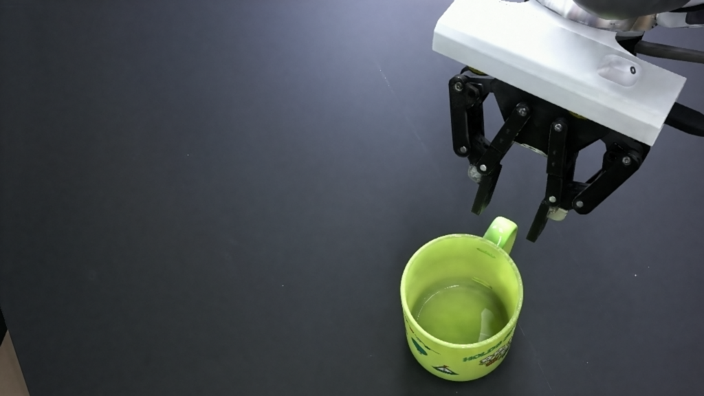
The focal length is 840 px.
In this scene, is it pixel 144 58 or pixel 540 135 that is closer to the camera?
pixel 540 135

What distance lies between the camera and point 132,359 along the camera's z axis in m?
0.688

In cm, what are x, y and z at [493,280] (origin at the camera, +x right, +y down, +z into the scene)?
(11.0, 6.5, 65.2)

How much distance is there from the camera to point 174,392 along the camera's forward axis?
672mm

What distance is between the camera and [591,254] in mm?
691

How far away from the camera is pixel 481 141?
60.1cm

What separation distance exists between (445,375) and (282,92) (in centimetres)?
31.1

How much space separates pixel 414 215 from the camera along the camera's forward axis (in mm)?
722

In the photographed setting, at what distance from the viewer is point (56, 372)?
690 mm

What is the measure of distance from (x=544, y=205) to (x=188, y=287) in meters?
0.310

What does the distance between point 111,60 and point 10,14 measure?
0.441 ft

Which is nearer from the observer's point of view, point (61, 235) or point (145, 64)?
point (61, 235)

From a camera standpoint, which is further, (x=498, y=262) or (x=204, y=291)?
(x=204, y=291)

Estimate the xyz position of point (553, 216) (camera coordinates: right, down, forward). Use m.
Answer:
(0.142, 0.013, 0.589)

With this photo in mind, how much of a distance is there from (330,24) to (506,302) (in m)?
0.335

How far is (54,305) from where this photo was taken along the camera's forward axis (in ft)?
2.350

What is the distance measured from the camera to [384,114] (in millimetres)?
770
